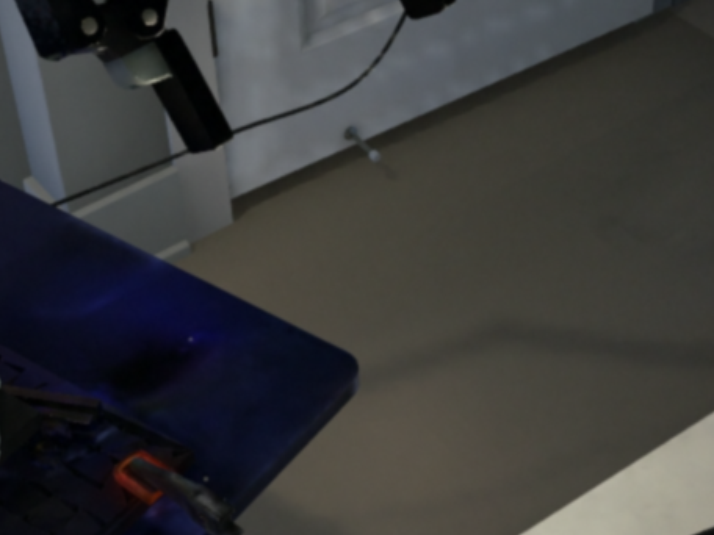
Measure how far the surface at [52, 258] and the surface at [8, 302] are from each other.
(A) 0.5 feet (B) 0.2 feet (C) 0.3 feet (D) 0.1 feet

(B) 0.2 feet

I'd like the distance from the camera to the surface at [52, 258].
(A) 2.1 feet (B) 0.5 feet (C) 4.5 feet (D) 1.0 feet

(C) 4.5 feet

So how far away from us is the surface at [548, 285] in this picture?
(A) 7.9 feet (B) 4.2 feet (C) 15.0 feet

(A) 7.9 feet

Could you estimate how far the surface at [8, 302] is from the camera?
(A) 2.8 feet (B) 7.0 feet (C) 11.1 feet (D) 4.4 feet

(D) 4.4 feet

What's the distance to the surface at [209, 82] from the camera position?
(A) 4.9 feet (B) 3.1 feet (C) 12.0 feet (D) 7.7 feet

(D) 7.7 feet

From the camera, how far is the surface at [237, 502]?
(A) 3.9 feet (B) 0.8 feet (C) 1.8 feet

(A) 3.9 feet

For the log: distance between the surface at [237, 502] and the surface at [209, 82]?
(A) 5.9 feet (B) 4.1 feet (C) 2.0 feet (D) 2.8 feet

(B) 4.1 feet

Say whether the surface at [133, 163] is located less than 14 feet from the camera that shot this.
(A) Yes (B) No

(A) Yes

